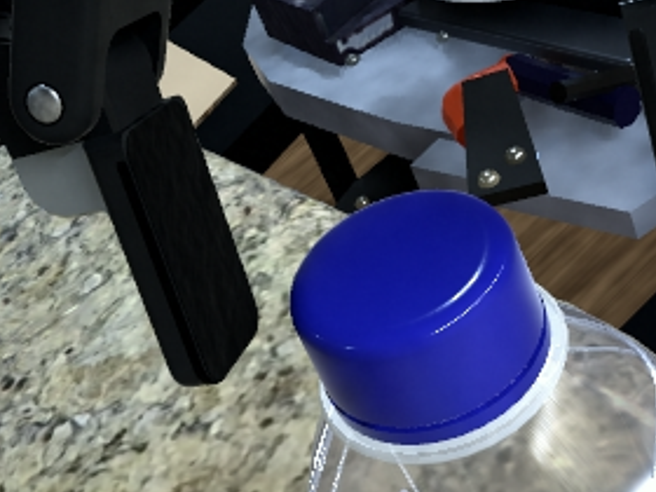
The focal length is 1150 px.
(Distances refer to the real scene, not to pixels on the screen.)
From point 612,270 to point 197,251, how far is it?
1.466 m

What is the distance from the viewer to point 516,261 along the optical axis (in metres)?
0.146

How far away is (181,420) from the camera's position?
41.4 cm

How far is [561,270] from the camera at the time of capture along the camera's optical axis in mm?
1607

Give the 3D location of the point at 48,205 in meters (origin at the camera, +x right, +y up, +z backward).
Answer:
(-0.039, 0.006, -0.157)

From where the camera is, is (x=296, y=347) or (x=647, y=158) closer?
(x=296, y=347)

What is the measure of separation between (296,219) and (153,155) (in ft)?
1.072

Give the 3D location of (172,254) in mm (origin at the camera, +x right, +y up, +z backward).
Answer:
(-21, -1, -154)

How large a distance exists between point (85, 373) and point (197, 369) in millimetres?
311

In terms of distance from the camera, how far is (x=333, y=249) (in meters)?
0.157

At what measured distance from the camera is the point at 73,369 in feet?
1.513

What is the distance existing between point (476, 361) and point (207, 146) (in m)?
1.161

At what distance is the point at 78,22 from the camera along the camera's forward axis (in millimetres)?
140

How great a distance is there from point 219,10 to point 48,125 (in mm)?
1432

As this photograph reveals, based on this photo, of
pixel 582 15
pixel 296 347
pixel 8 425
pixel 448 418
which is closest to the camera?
pixel 448 418

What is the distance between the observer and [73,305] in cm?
49.5

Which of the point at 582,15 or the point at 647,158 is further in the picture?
the point at 582,15

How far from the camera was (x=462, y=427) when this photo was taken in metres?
0.147

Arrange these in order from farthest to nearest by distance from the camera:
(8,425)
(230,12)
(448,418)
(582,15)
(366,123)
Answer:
(230,12), (366,123), (582,15), (8,425), (448,418)

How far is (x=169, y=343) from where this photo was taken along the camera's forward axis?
157 mm

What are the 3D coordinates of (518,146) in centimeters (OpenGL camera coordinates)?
(7.0, 3.6, -42.3)

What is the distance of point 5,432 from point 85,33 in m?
0.337

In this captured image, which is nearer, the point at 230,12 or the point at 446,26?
the point at 446,26
